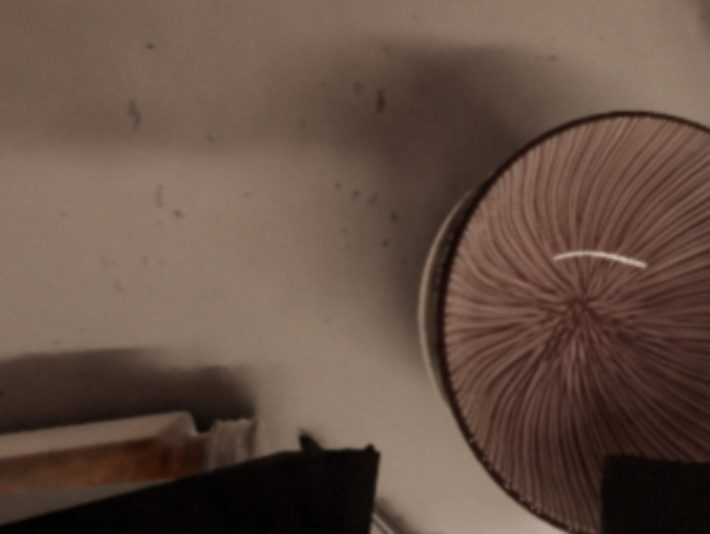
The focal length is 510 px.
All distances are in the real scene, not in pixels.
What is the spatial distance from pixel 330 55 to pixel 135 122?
83 millimetres

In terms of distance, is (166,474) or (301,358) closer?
(166,474)

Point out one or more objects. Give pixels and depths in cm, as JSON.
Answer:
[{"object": "purple striped bowl", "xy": [555, 371], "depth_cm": 16.8}]

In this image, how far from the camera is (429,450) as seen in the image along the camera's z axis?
21.4 cm

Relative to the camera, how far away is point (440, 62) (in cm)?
22.5

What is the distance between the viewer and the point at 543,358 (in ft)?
0.552

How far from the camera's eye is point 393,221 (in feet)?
0.719

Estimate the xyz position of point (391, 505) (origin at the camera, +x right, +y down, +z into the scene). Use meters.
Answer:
(0.018, 0.096, 0.212)

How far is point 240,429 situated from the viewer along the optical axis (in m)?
0.181

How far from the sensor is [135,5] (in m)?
0.220

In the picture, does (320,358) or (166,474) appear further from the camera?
(320,358)

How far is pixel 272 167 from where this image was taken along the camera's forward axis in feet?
0.717

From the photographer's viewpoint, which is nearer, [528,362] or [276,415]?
[528,362]

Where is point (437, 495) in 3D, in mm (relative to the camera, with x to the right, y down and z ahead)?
(37, 94, 213)

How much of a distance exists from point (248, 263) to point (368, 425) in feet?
0.268

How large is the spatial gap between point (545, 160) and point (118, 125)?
0.168 m

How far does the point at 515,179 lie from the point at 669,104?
6.38 inches

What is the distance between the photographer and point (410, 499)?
212 mm
